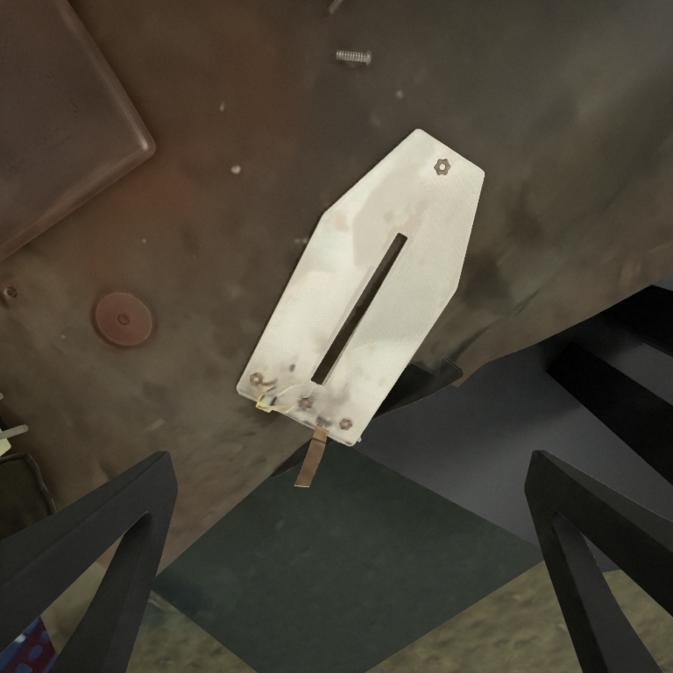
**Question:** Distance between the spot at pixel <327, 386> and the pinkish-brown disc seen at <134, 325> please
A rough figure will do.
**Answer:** About 11cm.

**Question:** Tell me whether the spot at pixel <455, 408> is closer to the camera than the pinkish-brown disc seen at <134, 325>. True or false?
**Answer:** False.

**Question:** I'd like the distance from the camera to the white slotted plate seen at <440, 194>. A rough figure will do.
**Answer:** About 21cm.

